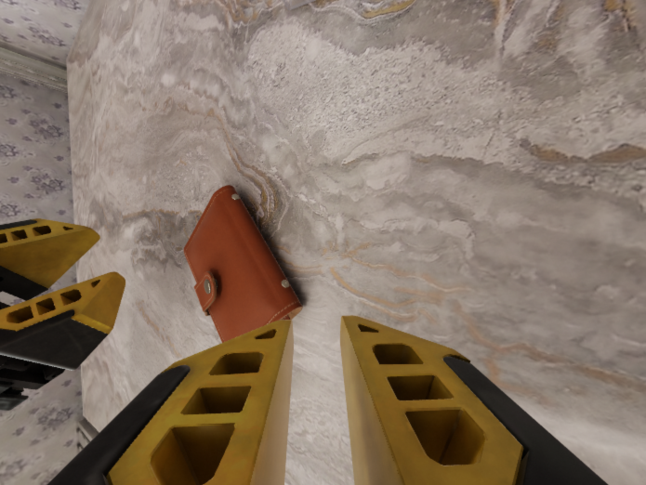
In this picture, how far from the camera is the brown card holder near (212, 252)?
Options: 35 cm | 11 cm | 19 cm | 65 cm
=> 19 cm
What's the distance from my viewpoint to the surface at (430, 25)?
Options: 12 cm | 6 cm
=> 12 cm
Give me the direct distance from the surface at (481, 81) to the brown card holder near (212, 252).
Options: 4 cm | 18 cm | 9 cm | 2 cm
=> 18 cm
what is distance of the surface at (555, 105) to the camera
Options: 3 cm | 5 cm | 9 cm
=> 9 cm
